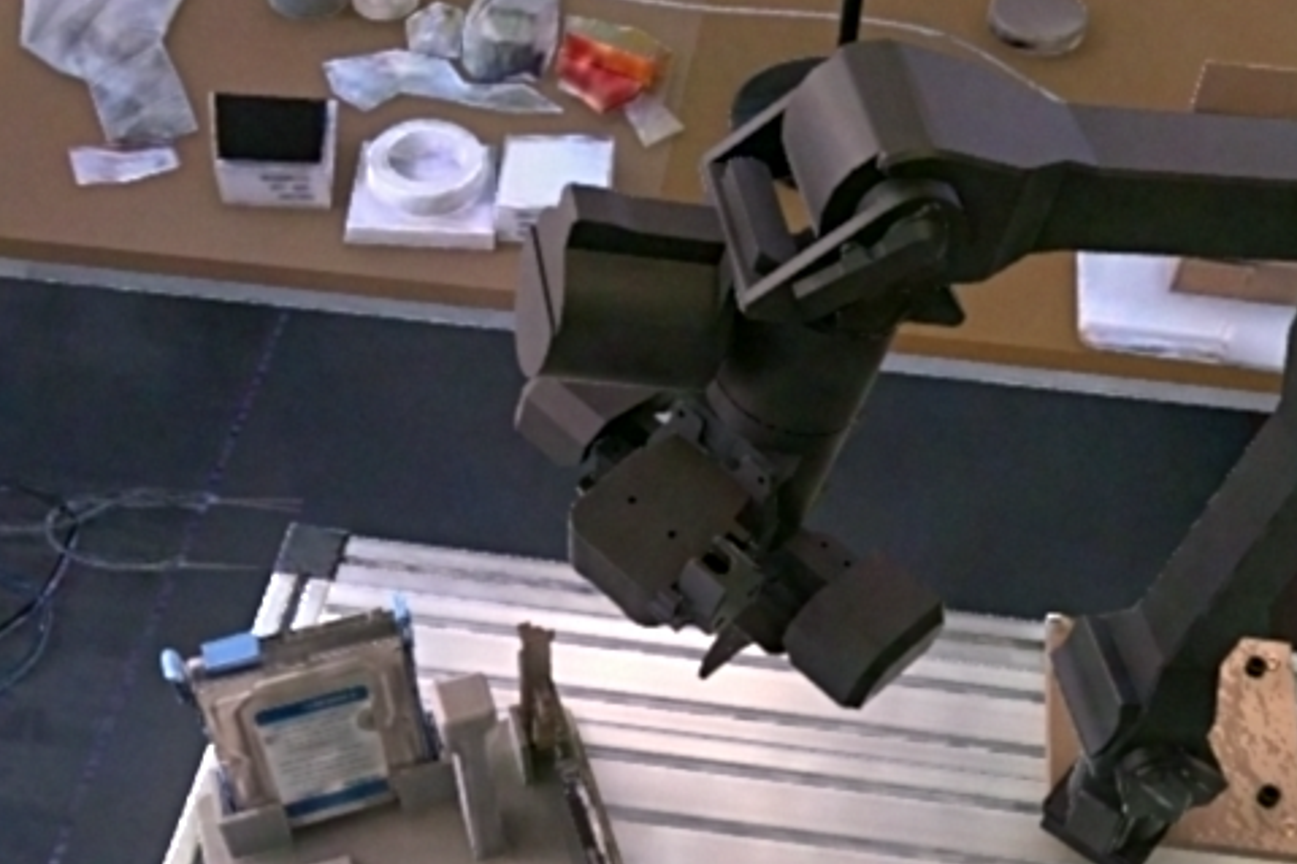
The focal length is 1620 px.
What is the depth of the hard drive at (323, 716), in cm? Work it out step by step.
Real size ≈ 10.8 cm
Edge pixels: (211, 745), (419, 693)
Size in pixels = √((419 − 211)² + (745 − 693)²) = 214 px
Distance from the camera = focal length × real size ÷ size in pixels = 1620 × 10.8 ÷ 214 = 81.8 cm
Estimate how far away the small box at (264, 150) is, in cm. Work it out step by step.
Real size ≈ 9.8 cm
Edge pixels: (214, 147), (332, 154)
Size in pixels = √((332 − 214)² + (154 − 147)²) = 118 px
Distance from the camera = focal length × real size ÷ size in pixels = 1620 × 9.8 ÷ 118 = 134.5 cm
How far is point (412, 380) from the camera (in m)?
2.311
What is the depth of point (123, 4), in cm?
151.0
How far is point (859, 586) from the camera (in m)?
0.619
